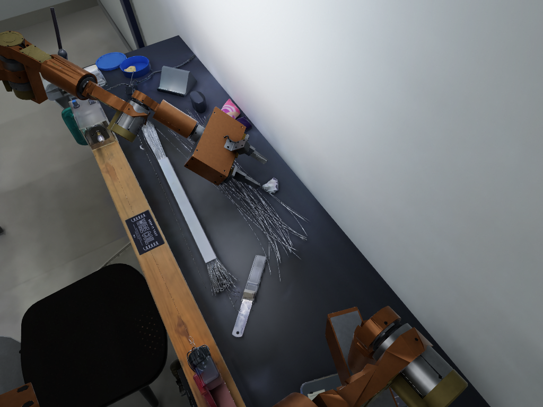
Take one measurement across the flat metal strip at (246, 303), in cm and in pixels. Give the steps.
Real size: about 17.1 cm
Opposite edges: (236, 336), (261, 255)
Apparent size = sqrt((261 - 236)^2 + (336 - 255)^2) = 85 px
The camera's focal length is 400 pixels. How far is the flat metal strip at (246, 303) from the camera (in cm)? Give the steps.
Distance from the camera = focal length * real size / apparent size = 400 * 17.1 / 85 = 80.5 cm
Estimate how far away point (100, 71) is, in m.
1.25
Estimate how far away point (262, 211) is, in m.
0.90
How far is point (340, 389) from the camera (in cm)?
33.1
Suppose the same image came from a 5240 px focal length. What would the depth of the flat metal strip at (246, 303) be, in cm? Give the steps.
Distance from the camera = focal length * real size / apparent size = 5240 * 17.1 / 85 = 1054.2 cm
